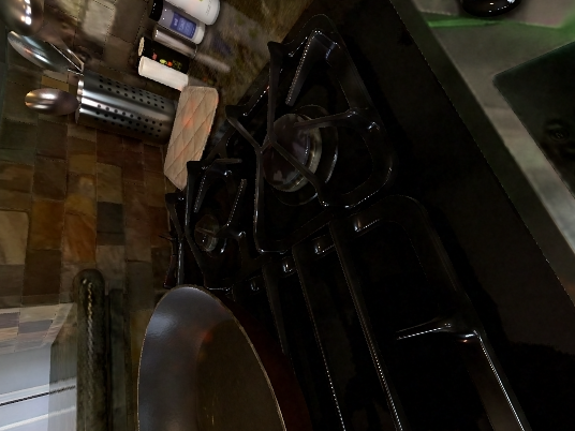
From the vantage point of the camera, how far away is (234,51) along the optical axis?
526 mm

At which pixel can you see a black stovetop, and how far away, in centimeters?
(317, 31), 28.5 centimeters

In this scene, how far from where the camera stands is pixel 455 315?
173 millimetres

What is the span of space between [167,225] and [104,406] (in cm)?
36.7

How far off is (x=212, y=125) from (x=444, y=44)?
0.419m

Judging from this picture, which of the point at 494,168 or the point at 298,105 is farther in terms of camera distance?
the point at 298,105

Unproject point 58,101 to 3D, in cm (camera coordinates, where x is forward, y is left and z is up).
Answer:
(60.7, 44.0, 22.0)

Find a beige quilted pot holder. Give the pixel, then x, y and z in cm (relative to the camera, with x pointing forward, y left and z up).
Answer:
(193,139), at (60.4, 18.2, 14.9)

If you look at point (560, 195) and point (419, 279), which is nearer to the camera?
point (560, 195)

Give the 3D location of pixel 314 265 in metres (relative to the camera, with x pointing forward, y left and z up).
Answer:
(0.327, -0.033, -0.057)

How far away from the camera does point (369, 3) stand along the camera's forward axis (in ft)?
1.017

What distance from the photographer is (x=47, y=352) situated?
2.817 ft

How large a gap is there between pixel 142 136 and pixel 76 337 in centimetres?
45.4

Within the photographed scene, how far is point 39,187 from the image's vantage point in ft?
1.883

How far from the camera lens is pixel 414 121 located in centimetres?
25.6

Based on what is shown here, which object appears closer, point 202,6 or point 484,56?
point 484,56

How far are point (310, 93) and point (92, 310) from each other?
0.462m

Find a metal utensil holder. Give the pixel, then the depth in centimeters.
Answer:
(142, 120), 68.7 centimeters

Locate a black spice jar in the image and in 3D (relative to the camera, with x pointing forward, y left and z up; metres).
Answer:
(168, 56), at (0.654, 0.245, 0.335)

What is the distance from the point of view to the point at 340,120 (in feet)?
0.827

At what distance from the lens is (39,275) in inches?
19.93
